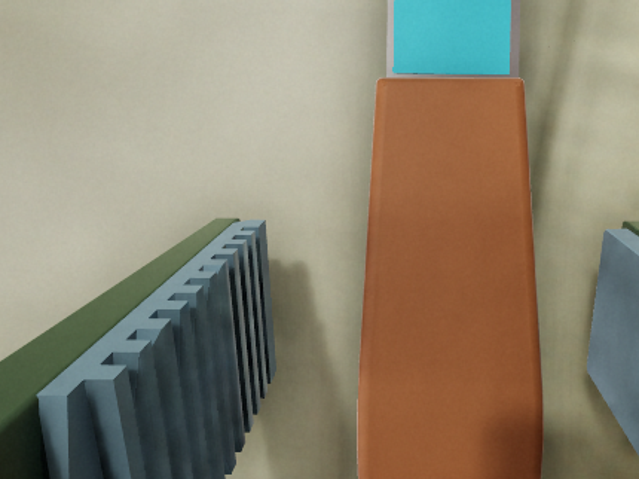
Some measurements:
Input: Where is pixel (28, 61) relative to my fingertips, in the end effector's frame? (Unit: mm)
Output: 67 mm to the left, 33 mm up, 23 mm forward.
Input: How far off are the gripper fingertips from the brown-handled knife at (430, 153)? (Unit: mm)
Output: 22 mm.
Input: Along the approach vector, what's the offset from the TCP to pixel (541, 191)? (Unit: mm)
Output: 16 mm.
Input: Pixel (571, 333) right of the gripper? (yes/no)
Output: Yes.
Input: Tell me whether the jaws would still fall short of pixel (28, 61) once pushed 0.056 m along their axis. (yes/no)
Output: No.
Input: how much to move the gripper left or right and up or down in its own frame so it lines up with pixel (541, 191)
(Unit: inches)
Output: 0.8 in to the right, 0.5 in up.
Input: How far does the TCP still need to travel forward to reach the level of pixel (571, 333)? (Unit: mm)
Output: 9 mm.
